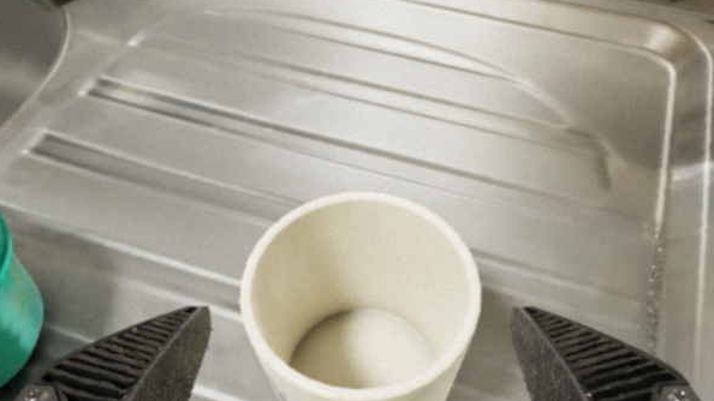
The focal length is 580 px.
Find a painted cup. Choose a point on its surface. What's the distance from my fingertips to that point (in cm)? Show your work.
Where the fingertips would meet: at (361, 287), depth ≈ 19.8 cm
Painted cup: at (361, 310), depth ≈ 27.0 cm
Ahead = object depth − fingertip depth = 27.0 − 19.8 = 7.2 cm
Right of the fingertips ≈ -0.1 cm
Down from the fingertips ≈ 1.6 cm
Distance = √(ahead² + right² + down²) = √(7.2² + (-0.1)² + 1.6²) = 7.4 cm
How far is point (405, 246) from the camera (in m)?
0.223
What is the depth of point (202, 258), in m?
0.295
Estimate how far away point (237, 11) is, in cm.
41.5
